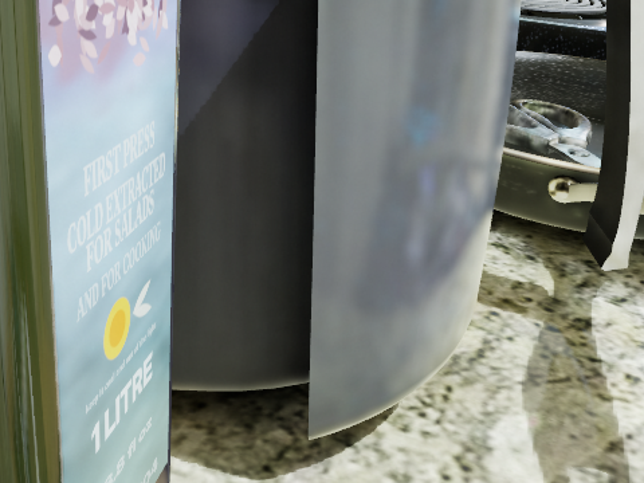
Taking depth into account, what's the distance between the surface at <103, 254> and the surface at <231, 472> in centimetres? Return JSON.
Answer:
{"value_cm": 12.1}
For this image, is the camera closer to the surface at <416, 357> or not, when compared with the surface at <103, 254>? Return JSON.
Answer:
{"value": false}
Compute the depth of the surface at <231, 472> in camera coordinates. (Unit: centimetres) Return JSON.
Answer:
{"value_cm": 24.9}
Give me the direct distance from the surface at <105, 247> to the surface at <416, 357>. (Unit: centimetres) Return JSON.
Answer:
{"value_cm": 12.5}
